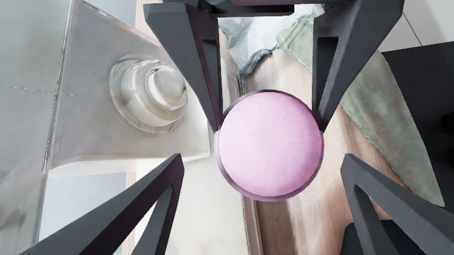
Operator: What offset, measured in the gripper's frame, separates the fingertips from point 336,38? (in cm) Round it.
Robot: 5 cm to the right, then 5 cm up, then 6 cm forward
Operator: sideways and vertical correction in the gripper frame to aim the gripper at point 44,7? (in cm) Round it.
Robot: 15 cm to the left, then 7 cm up
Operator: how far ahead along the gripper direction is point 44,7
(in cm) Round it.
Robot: 8 cm
